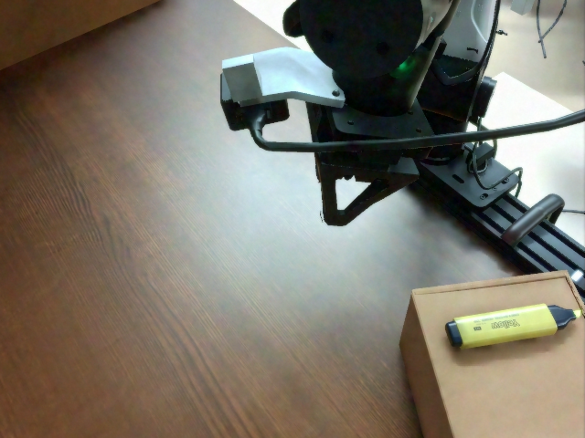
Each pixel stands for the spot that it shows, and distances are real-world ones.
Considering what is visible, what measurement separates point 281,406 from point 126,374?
6.05 inches

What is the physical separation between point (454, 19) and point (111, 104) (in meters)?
0.49

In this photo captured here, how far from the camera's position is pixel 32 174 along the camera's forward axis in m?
0.71

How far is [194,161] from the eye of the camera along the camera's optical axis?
716 mm

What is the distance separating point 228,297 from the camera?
1.935ft

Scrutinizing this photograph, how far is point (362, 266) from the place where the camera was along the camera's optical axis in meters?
0.61

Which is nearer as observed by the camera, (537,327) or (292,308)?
(537,327)

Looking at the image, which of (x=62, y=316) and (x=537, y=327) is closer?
(x=537, y=327)

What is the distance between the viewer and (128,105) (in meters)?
0.79

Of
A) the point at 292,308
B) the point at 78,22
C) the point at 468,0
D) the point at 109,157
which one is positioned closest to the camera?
the point at 468,0

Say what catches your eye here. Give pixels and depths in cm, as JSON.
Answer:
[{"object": "yellow highlighter", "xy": [481, 324], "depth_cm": 43.4}]

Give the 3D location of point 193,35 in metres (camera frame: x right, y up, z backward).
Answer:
(-0.158, 0.294, -0.892)

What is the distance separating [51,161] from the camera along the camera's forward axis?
725 millimetres

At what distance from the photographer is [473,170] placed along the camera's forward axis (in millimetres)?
610

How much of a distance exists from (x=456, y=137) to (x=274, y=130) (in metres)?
0.49

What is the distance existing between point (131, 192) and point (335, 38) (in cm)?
48.7

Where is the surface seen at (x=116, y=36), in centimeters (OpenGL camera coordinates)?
(-28.3, 29.4, -89.8)

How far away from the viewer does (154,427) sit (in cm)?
50.8
